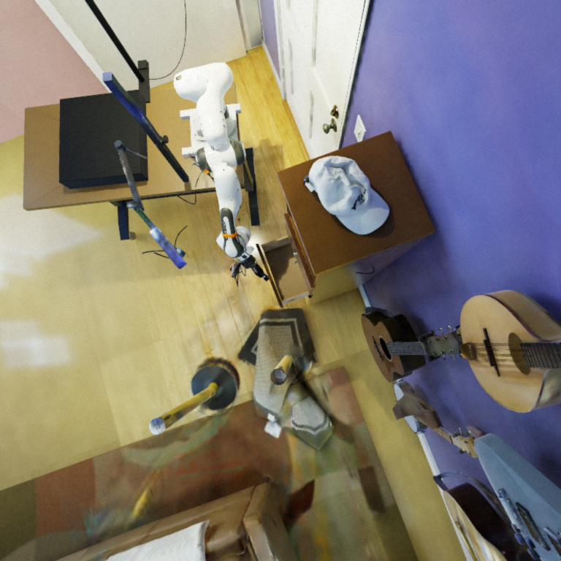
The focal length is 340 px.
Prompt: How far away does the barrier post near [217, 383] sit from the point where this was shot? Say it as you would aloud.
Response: two hundred forty-six centimetres

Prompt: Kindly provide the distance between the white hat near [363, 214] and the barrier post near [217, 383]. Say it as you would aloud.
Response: one hundred eighty-three centimetres

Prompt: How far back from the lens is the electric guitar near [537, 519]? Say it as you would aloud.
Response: seventy-nine centimetres

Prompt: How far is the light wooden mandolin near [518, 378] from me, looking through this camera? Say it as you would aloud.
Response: seventy-one centimetres

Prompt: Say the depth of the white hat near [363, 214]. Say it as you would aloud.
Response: one hundred six centimetres

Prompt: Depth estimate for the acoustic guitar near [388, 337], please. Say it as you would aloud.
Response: one hundred fifty-three centimetres

